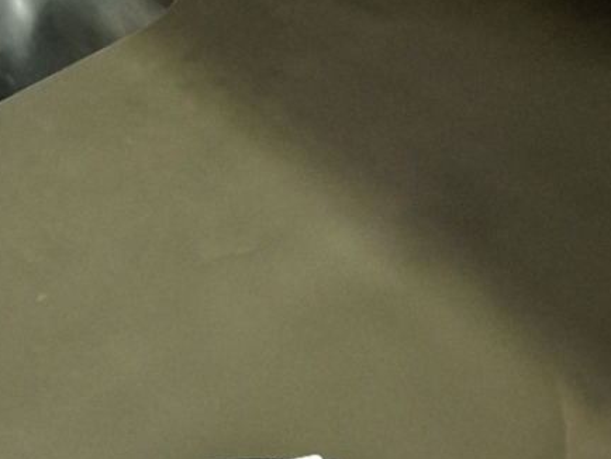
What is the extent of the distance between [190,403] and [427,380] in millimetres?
56

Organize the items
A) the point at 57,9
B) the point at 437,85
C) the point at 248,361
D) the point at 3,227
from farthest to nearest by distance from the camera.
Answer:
the point at 57,9 > the point at 437,85 > the point at 3,227 > the point at 248,361

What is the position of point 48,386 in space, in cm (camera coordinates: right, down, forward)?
(-6.0, 3.7, 28.1)

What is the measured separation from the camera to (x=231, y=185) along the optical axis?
0.328m

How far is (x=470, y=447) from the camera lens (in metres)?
0.274

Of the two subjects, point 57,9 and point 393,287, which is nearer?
point 393,287

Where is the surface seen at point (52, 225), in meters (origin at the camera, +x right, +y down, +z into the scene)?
(-0.067, -0.001, 0.315)

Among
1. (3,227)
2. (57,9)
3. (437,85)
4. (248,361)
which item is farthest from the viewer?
(57,9)

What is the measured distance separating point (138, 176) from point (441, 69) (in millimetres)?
99

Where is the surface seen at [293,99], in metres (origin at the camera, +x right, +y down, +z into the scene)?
(-0.004, -0.038, 0.353)

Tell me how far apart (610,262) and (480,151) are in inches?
1.94

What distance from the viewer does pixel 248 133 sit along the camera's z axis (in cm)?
34.2

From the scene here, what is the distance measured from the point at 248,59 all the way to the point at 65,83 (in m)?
0.056

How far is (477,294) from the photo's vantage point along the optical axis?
0.304 meters

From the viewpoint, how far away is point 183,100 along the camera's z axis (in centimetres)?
35.1

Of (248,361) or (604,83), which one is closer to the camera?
(248,361)

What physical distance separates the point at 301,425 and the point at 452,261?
64mm

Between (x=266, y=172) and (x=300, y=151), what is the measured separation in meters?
0.013

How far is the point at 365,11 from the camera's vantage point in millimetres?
382

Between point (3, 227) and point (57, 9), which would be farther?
point (57, 9)

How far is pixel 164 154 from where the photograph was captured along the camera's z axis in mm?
335

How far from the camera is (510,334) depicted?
11.67 inches

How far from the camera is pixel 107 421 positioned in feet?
0.901
